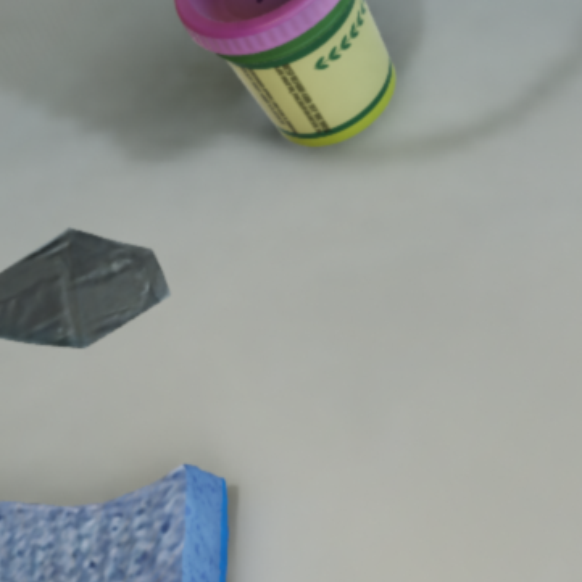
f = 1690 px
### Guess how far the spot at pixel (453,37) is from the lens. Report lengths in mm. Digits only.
489

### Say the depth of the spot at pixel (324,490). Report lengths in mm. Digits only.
415

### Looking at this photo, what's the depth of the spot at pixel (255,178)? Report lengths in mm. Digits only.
489

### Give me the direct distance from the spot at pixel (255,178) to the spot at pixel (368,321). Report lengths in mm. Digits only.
70

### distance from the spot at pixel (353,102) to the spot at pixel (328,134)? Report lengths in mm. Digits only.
13

